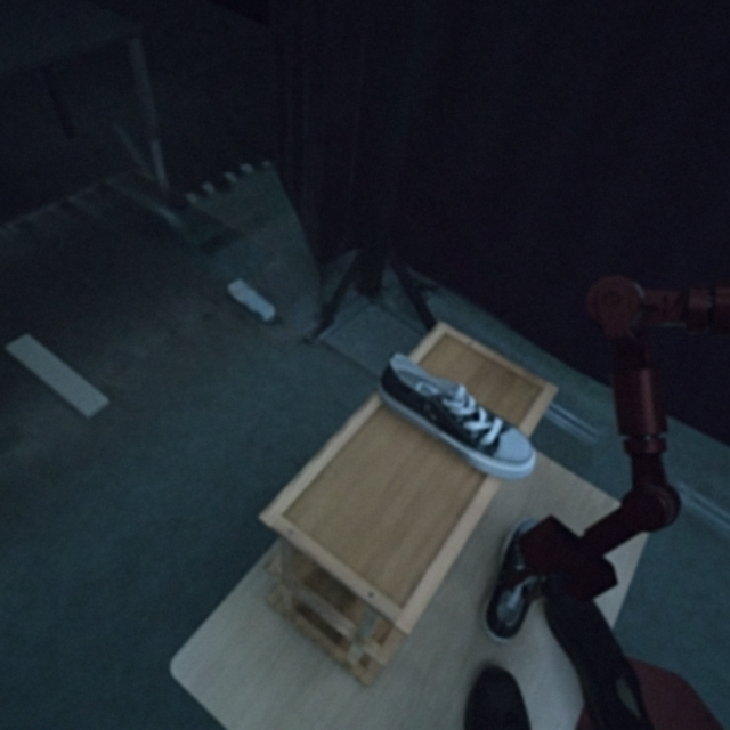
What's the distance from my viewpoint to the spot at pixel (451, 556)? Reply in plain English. The picture puts the spot at pixel (451, 556) at a depth of 67.5 cm.
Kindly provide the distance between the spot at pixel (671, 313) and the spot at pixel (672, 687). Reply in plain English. The distance from the spot at pixel (671, 313) to the spot at pixel (672, 687) is 104.8 cm.
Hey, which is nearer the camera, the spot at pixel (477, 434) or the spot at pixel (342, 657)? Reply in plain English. Weighing the spot at pixel (477, 434) against the spot at pixel (342, 657) for camera distance, the nearer is the spot at pixel (477, 434).
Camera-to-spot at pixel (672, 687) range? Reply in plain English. Along the camera's viewing axis, the spot at pixel (672, 687) is 126.1 cm out.
